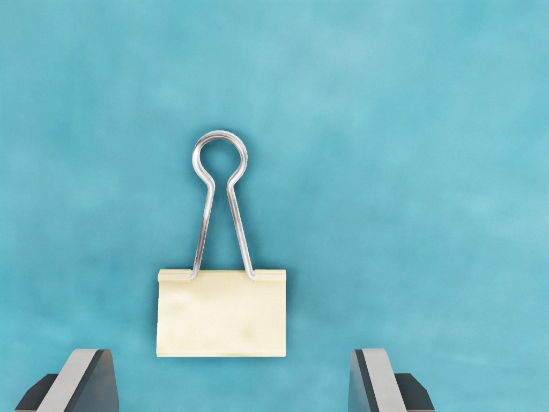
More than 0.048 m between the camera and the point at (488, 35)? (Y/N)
Y

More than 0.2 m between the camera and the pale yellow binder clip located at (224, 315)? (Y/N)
N

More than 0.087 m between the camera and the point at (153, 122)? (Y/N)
Y

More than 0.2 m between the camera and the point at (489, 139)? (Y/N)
N

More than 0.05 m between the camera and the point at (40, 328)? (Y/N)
Y

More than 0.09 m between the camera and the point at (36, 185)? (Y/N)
Y

